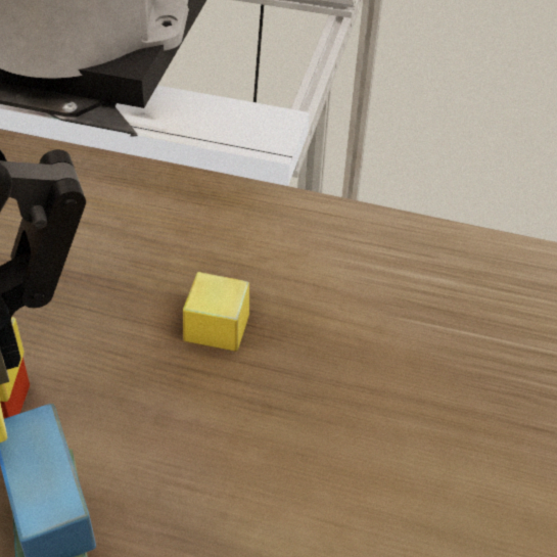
Question: Estimate the depth separation of the point at (x=539, y=318) relative to the blue bar at pixel (x=32, y=451). In cm, please. Roughly is fine. Reply in plain English.
Answer: 14 centimeters.

Question: What is the Euclidean distance between the blue bar at pixel (x=32, y=451) and the yellow cube at pixel (x=225, y=314)? In cm, please. Roughly is fine. Reply in plain English.
Answer: Close to 14 centimeters.

Question: what depth is the yellow cube at pixel (x=225, y=314) at
In cm, please. Roughly is fine. Reply in plain English.
Answer: Its depth is about 50 centimeters.

Question: I need to know if the point at (x=17, y=358) is closer than 20 centimeters to the camera.
Answer: No

Question: Are the camera and the point at (x=187, y=435) separated by more than 22 centimeters?
Answer: Yes

Question: The point at (x=144, y=36) is how far from the camera? In cm, please. Roughly is fine. Reply in plain English.
Answer: About 67 centimeters from the camera.

